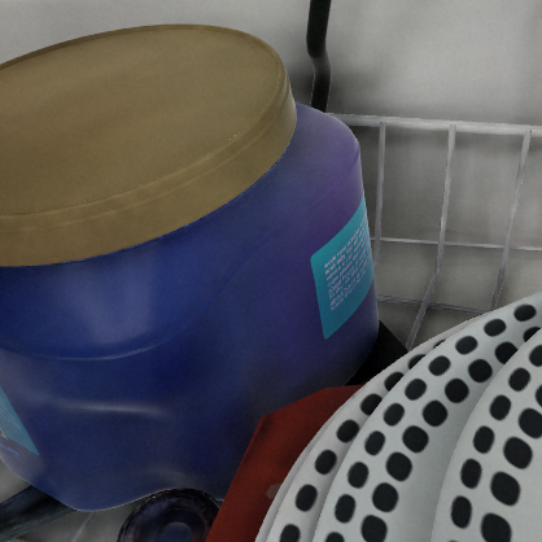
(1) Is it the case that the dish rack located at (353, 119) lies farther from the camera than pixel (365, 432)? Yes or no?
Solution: yes
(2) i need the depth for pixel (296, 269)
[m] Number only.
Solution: 0.301
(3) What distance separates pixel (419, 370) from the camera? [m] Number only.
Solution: 0.245
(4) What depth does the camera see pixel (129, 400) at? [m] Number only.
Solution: 0.262
